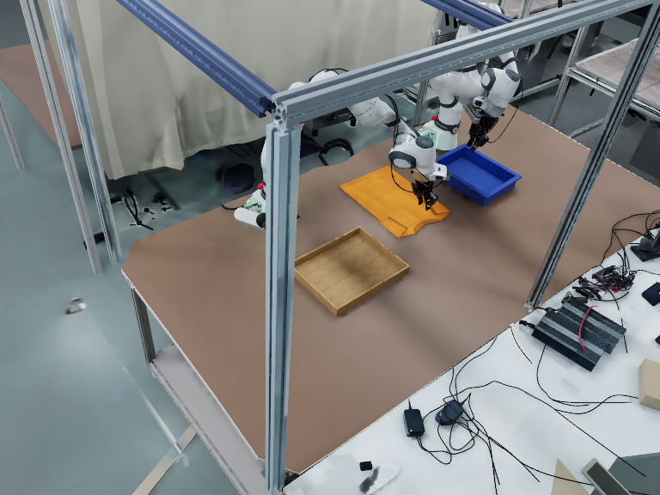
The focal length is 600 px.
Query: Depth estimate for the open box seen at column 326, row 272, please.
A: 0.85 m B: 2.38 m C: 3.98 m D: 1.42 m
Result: B
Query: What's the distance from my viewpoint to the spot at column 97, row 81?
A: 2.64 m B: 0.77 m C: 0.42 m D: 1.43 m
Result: A
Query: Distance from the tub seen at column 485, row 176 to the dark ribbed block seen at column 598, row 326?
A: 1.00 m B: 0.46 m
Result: A
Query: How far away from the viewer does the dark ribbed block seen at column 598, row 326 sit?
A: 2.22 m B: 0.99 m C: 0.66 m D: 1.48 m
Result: A
